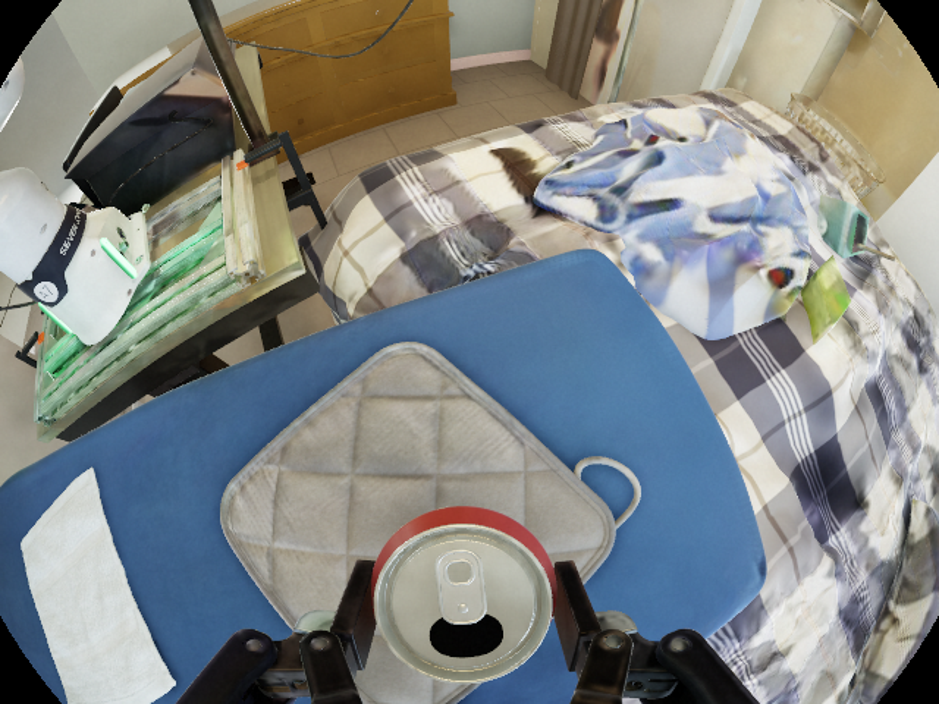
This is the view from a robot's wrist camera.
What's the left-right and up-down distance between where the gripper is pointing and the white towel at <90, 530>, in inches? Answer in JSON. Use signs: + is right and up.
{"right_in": -14.1, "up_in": -3.7}

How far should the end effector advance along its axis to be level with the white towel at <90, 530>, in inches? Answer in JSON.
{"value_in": 2.1}

